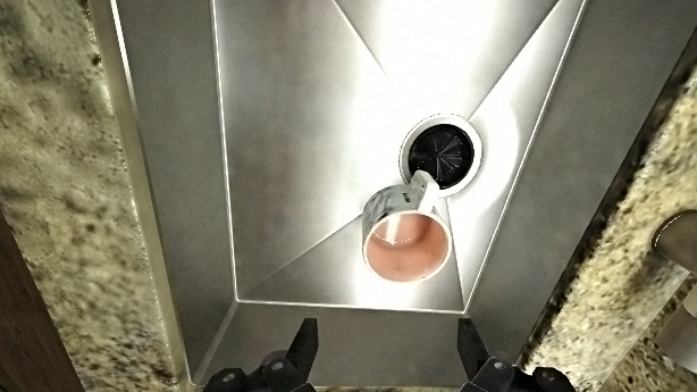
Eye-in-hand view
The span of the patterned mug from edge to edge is 9.2 cm.
